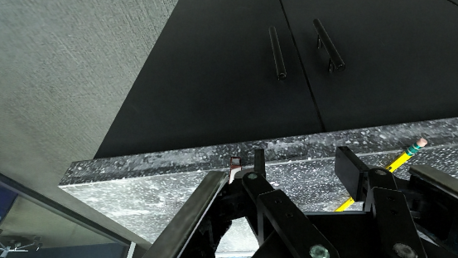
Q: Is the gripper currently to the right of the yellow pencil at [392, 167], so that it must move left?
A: no
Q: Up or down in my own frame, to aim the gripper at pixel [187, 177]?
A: down
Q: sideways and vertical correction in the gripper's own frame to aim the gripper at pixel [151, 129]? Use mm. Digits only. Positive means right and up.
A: [-184, -28]
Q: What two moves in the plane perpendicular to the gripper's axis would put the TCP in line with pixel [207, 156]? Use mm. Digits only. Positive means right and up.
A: [-88, -36]
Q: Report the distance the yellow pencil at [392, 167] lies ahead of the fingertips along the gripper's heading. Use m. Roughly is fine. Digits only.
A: 0.06
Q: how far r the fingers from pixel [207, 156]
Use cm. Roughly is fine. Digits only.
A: 12
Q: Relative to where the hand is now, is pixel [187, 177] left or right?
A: left
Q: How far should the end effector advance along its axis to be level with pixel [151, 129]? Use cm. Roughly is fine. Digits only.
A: 15
